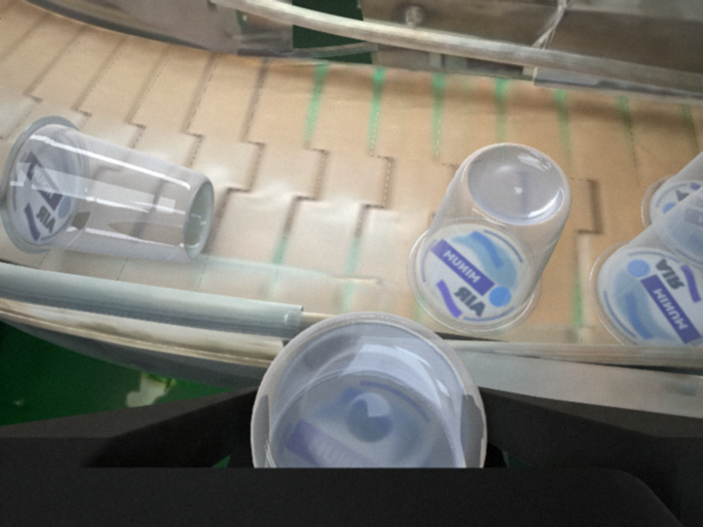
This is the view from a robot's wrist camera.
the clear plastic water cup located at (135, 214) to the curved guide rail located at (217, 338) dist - 6.6 centimetres.
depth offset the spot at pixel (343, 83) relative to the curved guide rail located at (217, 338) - 9.9 centimetres.
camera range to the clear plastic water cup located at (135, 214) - 22.8 centimetres.
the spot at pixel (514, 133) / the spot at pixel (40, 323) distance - 27.8 centimetres.
